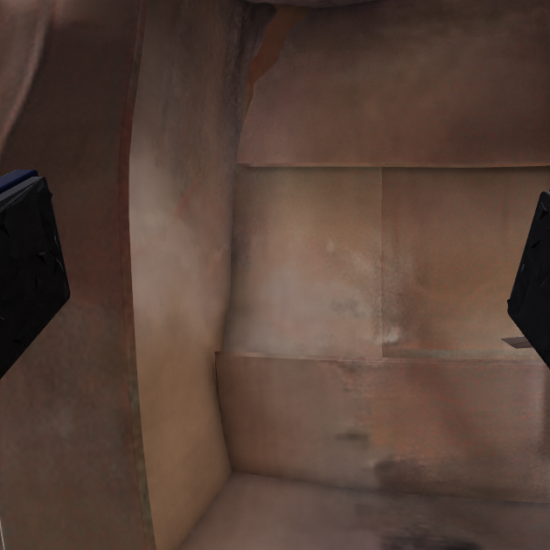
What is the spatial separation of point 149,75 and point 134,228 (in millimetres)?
103

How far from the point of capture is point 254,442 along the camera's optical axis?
387mm

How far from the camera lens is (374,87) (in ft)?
1.339

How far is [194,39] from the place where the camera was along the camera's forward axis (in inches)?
13.85

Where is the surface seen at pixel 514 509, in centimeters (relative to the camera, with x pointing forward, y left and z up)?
(33.7, -17.2, -16.9)

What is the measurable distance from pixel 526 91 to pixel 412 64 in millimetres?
94

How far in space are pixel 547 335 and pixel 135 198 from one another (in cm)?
24.4

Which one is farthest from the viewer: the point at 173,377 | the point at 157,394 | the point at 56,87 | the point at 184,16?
the point at 184,16

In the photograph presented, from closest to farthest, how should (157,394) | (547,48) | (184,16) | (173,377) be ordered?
(157,394) < (173,377) < (184,16) < (547,48)

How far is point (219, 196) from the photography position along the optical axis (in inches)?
16.26

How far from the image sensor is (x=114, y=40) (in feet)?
0.648

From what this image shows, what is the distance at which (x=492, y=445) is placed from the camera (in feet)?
1.137

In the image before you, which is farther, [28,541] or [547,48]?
[547,48]

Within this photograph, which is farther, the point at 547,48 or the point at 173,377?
the point at 547,48

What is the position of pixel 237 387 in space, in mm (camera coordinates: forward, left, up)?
(379, 30, -91)

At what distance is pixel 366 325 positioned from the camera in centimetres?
39.9

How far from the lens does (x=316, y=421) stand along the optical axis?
1.211 feet

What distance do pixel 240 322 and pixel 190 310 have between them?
88 mm

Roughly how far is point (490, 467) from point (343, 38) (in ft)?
1.223

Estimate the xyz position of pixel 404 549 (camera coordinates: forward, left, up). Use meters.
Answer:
(0.287, -0.079, -0.168)

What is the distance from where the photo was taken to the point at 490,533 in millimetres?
304

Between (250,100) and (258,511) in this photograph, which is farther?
(250,100)

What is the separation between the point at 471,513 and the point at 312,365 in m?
0.151
